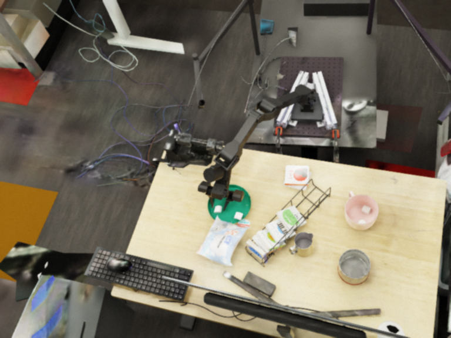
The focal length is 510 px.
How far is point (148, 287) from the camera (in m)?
1.962
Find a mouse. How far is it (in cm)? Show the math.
Location: (123, 268)
Edge pixels: (106, 265), (132, 265)
Size in pixels = 132 − 106 = 26 px
True size ≈ 10.3 cm
Distance from the camera = focal length × true size / size in pixels = 510 × 10.3 / 26 = 202.0 cm
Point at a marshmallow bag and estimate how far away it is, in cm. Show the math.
Location: (217, 243)
Edge pixels: (207, 234), (236, 246)
Size in pixels = √((236 − 207)² + (246 − 234)²) = 31 px
True size ≈ 12.5 cm
Distance from the camera = focal length × true size / size in pixels = 510 × 12.5 / 31 = 205.6 cm
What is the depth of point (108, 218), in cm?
308.2
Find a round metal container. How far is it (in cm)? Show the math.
Location: (355, 264)
Edge pixels: (354, 248), (354, 285)
Size in pixels = 285 − 248 = 37 px
True size ≈ 13.5 cm
Distance from the camera = focal length × true size / size in pixels = 510 × 13.5 / 37 = 186.1 cm
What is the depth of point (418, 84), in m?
3.194
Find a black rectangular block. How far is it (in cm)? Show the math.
Location: (253, 283)
Edge pixels: (244, 276), (274, 292)
Size in pixels = √((274 − 244)² + (292 − 276)²) = 34 px
True size ≈ 12.6 cm
Distance from the camera = focal length × true size / size in pixels = 510 × 12.6 / 34 = 189.0 cm
